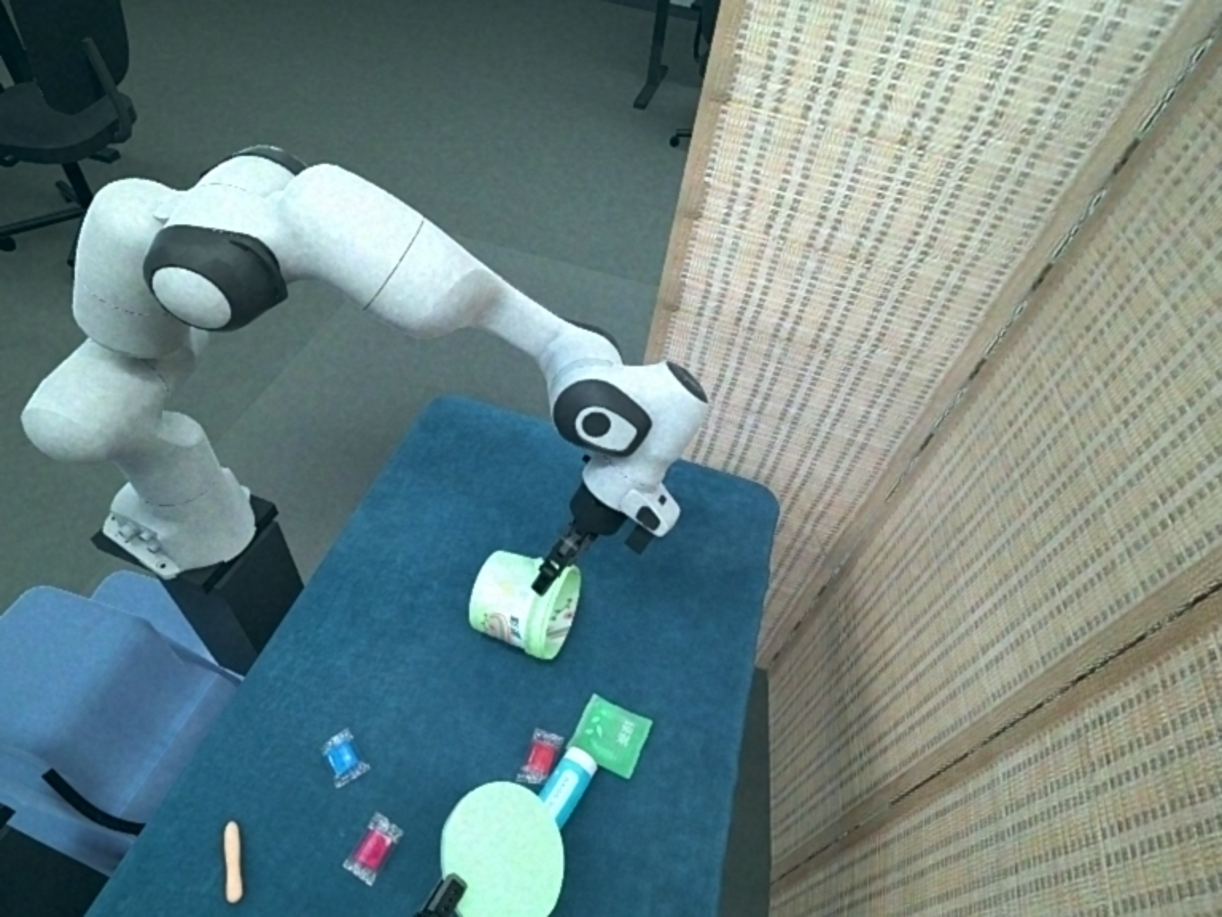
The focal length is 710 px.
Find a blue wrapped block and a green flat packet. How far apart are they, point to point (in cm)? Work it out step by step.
Blue wrapped block: pixel (342, 755), depth ≈ 94.4 cm
Green flat packet: pixel (611, 733), depth ≈ 100.9 cm
Gap in the image plane ≈ 35.8 cm
Depth gap = 100.9 - 94.4 = 6.5 cm
Distance = √(gap in the image plane² + depth gap²) = √(35.8² + 6.5²) = 36.4 cm
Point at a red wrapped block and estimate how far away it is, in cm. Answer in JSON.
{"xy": [549, 749], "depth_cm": 97.9}
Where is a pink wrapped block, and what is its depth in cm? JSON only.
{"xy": [376, 850], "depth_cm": 87.6}
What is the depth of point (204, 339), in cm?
94.6
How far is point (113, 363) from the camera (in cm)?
83.1
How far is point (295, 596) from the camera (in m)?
1.32
